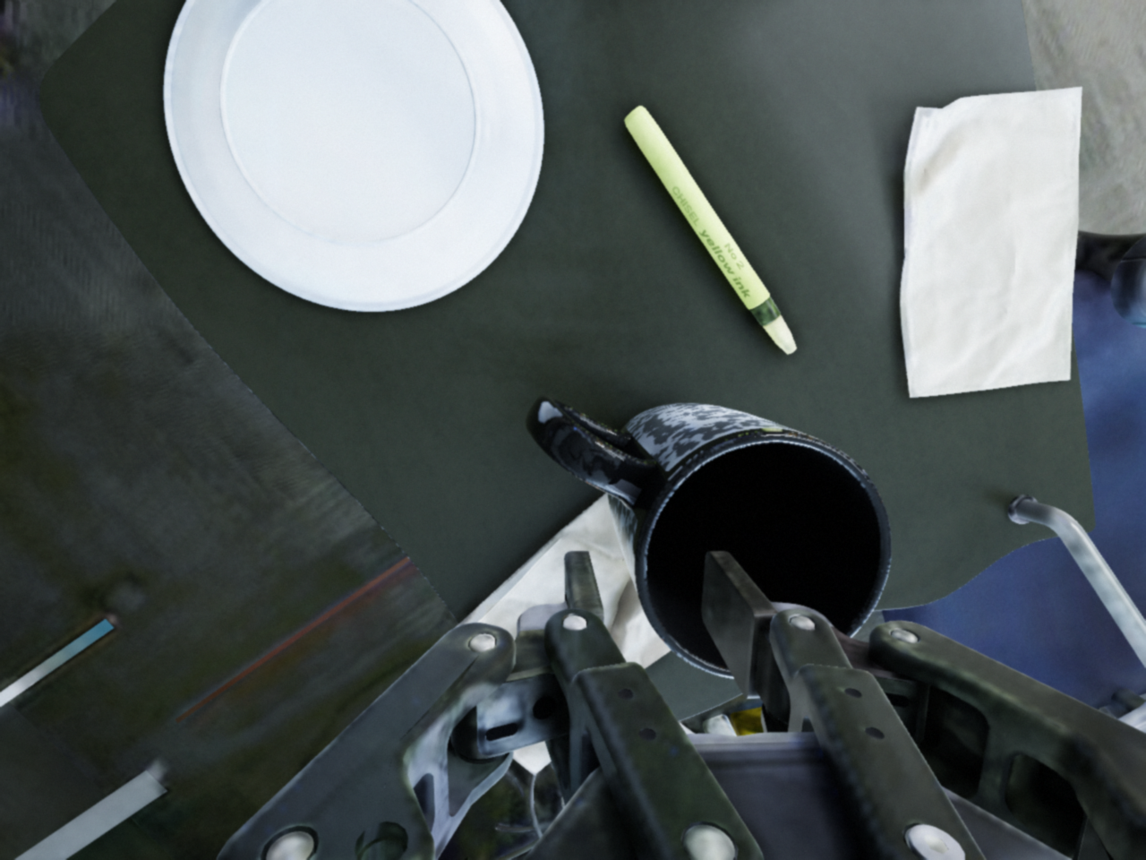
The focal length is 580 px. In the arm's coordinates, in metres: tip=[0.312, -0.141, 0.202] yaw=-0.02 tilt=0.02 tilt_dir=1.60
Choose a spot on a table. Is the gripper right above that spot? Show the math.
Table: at (1091, 565)
Where the gripper would land: (587, 448)
Error right in the picture ~ 0.284 m
Error up in the picture ~ -0.055 m
Picture right, in the arm's axes = (cos(yaw), sin(yaw)) = (cos(-0.02), sin(-0.02)) = (1.000, -0.020)
Picture up, in the arm's axes = (-sin(yaw), cos(yaw)) = (0.020, 1.000)
Move = error right * picture right + error up * picture up = 0.284 * (1.000, -0.020) + (-0.055) * (0.020, 1.000) = (0.283, -0.061) m
Target = tip + move = (0.312, -0.141) + (0.283, -0.061) = (0.595, -0.202) m
Length of the move = sqrt(0.283**2 + (-0.061)**2) = 0.289 m
Lined up (within 0.02 m)? 0.289 >= 0.02, so no
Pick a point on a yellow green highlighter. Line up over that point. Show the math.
Yellow green highlighter: at (674, 167)
Where the gripper would land: (587, 448)
Error right in the picture ~ 0.041 m
Error up in the picture ~ 0.155 m
Picture right, in the arm's axes = (cos(yaw), sin(yaw)) = (cos(-0.02), sin(-0.02)) = (1.000, -0.020)
Picture up, in the arm's axes = (-sin(yaw), cos(yaw)) = (0.020, 1.000)
Move = error right * picture right + error up * picture up = 0.041 * (1.000, -0.020) + 0.155 * (0.020, 1.000) = (0.044, 0.154) m
Target = tip + move = (0.312, -0.141) + (0.044, 0.154) = (0.356, 0.013) m
Length of the move = sqrt(0.044**2 + 0.154**2) = 0.160 m
Already lined up (within 0.02 m)? 0.160 >= 0.02, so no
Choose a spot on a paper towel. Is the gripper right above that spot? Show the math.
Paper towel: at (1016, 295)
Where the gripper would land: (587, 448)
Error right in the picture ~ 0.251 m
Error up in the picture ~ 0.095 m
Picture right, in the arm's axes = (cos(yaw), sin(yaw)) = (cos(-0.02), sin(-0.02)) = (1.000, -0.020)
Picture up, in the arm's axes = (-sin(yaw), cos(yaw)) = (0.020, 1.000)
Move = error right * picture right + error up * picture up = 0.251 * (1.000, -0.020) + 0.095 * (0.020, 1.000) = (0.253, 0.090) m
Target = tip + move = (0.312, -0.141) + (0.253, 0.090) = (0.565, -0.051) m
Length of the move = sqrt(0.253**2 + 0.090**2) = 0.269 m
Lined up (within 0.02 m)? 0.269 >= 0.02, so no
